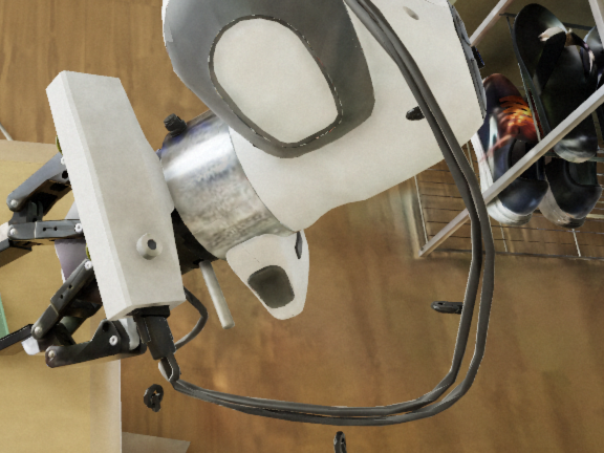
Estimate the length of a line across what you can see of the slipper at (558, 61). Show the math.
True size ≈ 11.3 cm
Edges: (524, 74), (591, 50)
Size in pixels = sqrt((591 - 524)^2 + (74 - 50)^2) = 71 px
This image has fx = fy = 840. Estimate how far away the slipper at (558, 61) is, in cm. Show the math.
Distance from the camera = focal length * true size / size in pixels = 840 * 11.3 / 71 = 133.7 cm
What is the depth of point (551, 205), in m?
1.549
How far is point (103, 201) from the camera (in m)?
0.414
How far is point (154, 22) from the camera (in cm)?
173.0
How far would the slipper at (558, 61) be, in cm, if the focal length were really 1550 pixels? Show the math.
Distance from the camera = focal length * true size / size in pixels = 1550 * 11.3 / 71 = 246.7 cm
